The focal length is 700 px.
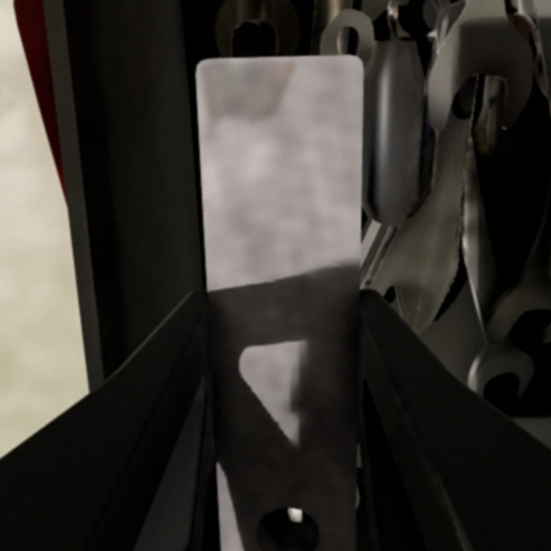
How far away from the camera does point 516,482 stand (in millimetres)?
61

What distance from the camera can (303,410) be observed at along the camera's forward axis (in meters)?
0.117

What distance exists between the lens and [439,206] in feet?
0.760

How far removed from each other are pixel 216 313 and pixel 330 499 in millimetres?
39

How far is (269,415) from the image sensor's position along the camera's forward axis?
0.118 m

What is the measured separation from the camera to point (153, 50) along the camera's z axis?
0.652ft

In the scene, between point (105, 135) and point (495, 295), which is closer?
point (105, 135)

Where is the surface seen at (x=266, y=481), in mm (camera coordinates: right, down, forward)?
(-2, 35, 122)

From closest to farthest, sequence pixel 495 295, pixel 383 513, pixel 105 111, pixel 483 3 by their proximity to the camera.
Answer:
pixel 383 513
pixel 105 111
pixel 483 3
pixel 495 295

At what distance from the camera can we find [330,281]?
11.0 cm

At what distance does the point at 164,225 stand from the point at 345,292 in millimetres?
111

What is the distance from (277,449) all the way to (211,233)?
39 mm

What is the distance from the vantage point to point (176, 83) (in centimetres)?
22.4

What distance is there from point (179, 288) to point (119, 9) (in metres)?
0.091

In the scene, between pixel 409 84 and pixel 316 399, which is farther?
pixel 409 84

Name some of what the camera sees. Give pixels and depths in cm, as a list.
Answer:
- grey metal bar [288,292]: 11.1 cm

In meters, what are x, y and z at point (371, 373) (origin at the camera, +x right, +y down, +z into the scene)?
(0.013, 0.013, 0.096)

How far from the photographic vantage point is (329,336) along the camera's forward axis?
113mm
